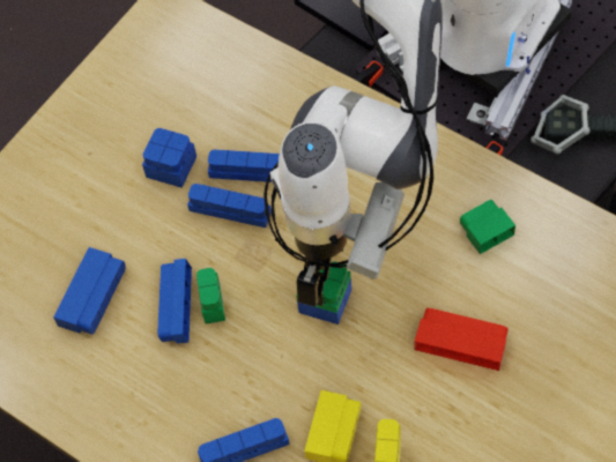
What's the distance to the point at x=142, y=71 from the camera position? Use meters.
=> 2.35 m
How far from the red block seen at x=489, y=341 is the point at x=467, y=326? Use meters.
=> 0.04 m
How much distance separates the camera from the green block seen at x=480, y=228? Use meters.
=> 2.12 m
